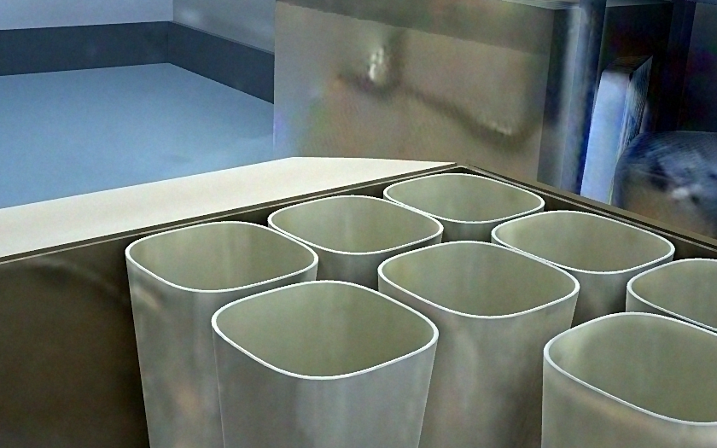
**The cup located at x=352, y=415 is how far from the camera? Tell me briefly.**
The camera is separated from the cup located at x=352, y=415 by 48.6 cm.

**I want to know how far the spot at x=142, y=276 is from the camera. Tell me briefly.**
The depth of the spot at x=142, y=276 is 59.1 cm.

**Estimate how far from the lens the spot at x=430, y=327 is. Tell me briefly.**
The z-distance from the camera to the spot at x=430, y=327 is 53.4 cm.

